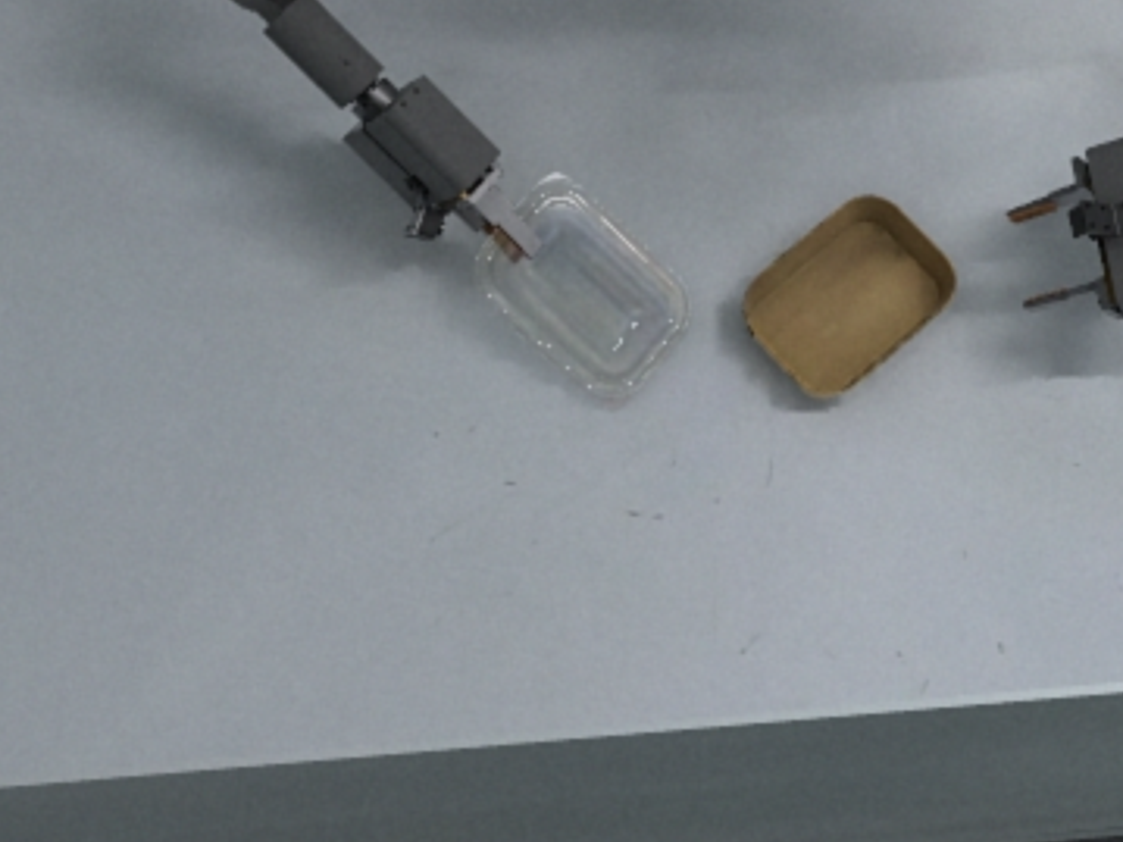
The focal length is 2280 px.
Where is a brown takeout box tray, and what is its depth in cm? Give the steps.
Location: (868, 273)
Edge pixels: (774, 359), (922, 230)
Size in pixels = √((922 − 774)² + (359 − 230)²) = 196 px
Real size ≈ 16.1 cm
Depth = focal length × real size ÷ size in pixels = 2280 × 16.1 ÷ 196 = 187.3 cm
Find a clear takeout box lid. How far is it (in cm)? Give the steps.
Location: (611, 336)
Edge pixels: (533, 346), (634, 232)
Size in pixels = √((634 − 533)² + (346 − 232)²) = 152 px
Real size ≈ 12.5 cm
Depth = focal length × real size ÷ size in pixels = 2280 × 12.5 ÷ 152 = 187.5 cm
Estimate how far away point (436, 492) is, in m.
1.757
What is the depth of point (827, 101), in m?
1.940
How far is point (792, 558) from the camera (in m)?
1.771
